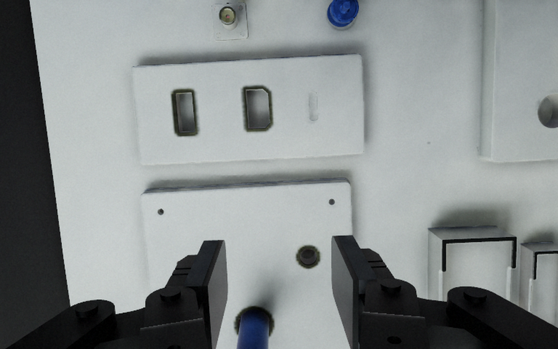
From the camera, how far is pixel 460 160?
0.242m

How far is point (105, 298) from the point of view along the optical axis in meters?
0.251

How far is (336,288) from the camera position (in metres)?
0.145

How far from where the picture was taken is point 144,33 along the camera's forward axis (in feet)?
0.750

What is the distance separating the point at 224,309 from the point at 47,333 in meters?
0.060

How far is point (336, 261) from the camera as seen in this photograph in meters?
0.143

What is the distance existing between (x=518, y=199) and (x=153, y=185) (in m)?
0.200

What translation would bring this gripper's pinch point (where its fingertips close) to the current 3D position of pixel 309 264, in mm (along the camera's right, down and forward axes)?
(17, 16, 92)

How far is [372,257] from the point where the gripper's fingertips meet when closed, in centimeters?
3.1

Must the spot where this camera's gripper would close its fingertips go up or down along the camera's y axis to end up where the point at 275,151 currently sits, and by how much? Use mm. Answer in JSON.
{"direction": "up", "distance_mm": 44}

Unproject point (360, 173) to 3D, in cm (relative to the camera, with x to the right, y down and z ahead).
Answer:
(4.4, -0.1, 24.2)

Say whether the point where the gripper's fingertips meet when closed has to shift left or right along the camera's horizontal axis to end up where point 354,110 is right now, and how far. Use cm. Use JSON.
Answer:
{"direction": "right", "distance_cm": 3.9}

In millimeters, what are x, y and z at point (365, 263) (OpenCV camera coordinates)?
(24, 25, 127)

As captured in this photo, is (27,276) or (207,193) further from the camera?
(27,276)

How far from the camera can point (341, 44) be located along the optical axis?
231 millimetres

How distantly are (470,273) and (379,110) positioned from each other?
106mm

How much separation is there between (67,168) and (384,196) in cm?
17.2

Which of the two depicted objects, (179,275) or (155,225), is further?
(155,225)

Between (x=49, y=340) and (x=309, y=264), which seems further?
(x=309, y=264)

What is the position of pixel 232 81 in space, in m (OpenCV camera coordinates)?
(-0.024, -0.047, 0.225)

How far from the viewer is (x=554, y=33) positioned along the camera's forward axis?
0.219 metres

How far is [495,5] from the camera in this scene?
0.711 feet

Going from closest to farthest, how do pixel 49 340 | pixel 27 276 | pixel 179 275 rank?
pixel 49 340 < pixel 179 275 < pixel 27 276

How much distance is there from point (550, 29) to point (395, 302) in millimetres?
186

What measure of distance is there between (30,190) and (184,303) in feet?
0.604

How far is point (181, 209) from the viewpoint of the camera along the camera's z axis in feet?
0.769

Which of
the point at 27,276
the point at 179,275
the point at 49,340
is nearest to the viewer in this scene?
the point at 49,340
